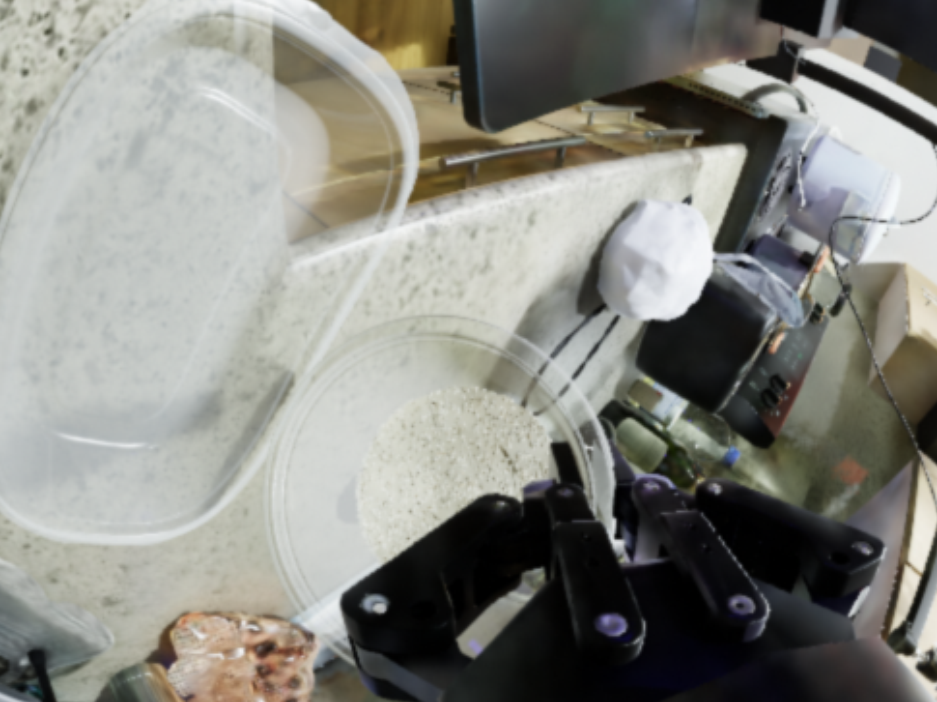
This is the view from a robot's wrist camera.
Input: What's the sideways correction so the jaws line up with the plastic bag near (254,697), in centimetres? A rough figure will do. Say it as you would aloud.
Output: Left: twenty-seven centimetres.
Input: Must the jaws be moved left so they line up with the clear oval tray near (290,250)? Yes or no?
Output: Yes.
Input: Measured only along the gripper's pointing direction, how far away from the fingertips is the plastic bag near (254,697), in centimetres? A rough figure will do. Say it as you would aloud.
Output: Nine centimetres.
